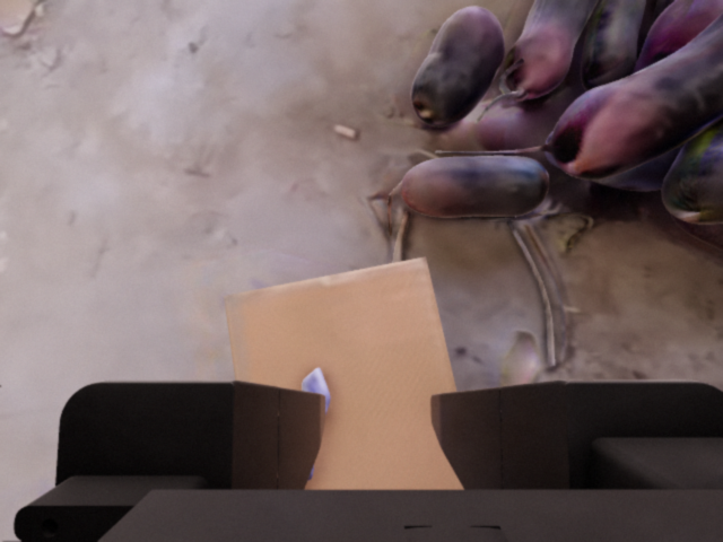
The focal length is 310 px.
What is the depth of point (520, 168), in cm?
29.9
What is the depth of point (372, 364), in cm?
17.9
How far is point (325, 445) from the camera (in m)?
0.175
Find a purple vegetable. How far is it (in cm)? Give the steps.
Pixel: (519, 176)
Edges: (461, 157), (470, 216)
Span in pixels = √((470 - 461)² + (216 - 157)²) = 60 px
Physical span ≈ 6.2 cm
Depth = focal length × physical span / span in pixels = 310 × 6.2 / 60 = 32.0 cm
